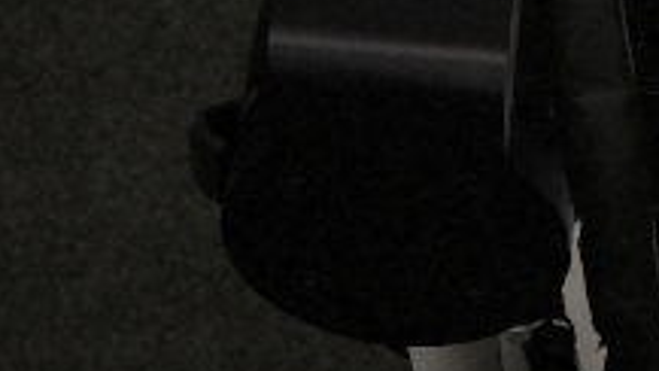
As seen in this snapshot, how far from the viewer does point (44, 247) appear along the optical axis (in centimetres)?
157.4

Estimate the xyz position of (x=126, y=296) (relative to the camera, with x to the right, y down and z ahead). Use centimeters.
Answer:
(-13.9, 7.6, 156.0)

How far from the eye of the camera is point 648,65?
0.486 metres

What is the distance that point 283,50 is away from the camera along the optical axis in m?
0.334

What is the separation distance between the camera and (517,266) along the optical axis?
363mm

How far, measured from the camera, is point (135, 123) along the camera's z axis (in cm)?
158.7

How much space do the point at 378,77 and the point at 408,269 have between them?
45 mm

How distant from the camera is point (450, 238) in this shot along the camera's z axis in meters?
0.359

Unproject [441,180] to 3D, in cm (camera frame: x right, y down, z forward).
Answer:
(1.7, -0.1, 34.8)

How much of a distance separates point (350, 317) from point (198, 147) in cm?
4.0

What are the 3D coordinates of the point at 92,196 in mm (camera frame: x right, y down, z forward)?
(-163, 8, 1578)

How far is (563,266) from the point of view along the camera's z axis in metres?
0.361

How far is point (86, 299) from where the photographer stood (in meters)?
1.562

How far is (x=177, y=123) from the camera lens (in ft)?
5.197
